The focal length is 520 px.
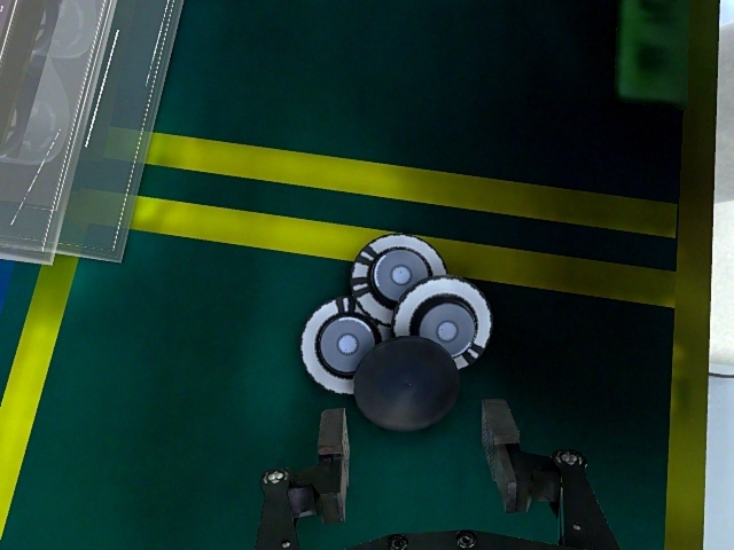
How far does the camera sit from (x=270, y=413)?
21.1cm

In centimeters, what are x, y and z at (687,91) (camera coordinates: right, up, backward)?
(14.2, 8.2, -23.0)

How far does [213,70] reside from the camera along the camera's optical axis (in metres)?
0.24

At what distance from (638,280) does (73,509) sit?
0.25 metres

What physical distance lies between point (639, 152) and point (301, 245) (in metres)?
0.15

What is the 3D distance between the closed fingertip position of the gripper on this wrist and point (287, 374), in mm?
64

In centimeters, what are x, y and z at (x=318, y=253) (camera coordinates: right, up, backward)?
(-2.1, 0.9, -22.2)

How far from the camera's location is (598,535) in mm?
124

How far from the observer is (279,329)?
21.7 cm

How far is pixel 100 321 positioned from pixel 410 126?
6.24 inches

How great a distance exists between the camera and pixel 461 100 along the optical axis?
0.23 metres

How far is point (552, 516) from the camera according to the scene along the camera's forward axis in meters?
0.20

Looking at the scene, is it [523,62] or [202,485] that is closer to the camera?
[202,485]

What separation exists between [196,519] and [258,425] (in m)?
0.04

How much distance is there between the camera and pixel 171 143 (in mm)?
234

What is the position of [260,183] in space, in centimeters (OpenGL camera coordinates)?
(-4.7, 4.0, -22.9)

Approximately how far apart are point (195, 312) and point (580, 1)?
0.736 ft

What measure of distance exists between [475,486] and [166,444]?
0.410ft

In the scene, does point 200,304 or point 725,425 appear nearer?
point 200,304

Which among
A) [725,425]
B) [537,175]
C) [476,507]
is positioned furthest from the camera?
[725,425]

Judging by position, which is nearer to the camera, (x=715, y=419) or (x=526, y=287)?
(x=526, y=287)

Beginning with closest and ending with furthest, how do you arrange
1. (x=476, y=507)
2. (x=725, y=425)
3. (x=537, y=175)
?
(x=476, y=507) → (x=537, y=175) → (x=725, y=425)

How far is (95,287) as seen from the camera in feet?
0.73

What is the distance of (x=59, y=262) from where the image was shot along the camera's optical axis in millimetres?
225

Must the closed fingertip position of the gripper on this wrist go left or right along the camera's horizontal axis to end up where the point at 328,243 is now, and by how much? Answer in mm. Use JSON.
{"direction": "left", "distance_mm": 33}

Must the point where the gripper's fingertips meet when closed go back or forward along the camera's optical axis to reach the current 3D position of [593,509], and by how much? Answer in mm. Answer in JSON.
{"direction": "back", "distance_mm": 43}

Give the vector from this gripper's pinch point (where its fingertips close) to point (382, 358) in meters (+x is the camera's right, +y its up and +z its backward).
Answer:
(-0.010, 0.022, -0.019)
